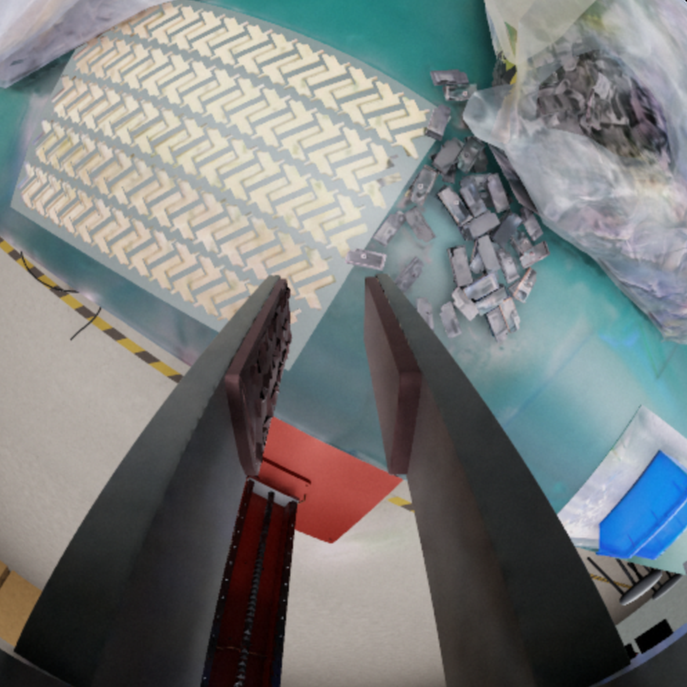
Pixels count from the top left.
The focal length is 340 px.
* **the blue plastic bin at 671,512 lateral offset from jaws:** right by 33.2 cm
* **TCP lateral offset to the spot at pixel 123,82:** left by 12.6 cm
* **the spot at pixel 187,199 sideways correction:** left by 8.0 cm
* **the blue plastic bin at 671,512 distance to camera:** 19.1 cm
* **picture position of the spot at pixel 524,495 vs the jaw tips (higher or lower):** lower
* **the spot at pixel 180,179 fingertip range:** 13.6 cm
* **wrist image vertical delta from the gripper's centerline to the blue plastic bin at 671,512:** down by 19.2 cm
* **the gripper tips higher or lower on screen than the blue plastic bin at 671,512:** higher
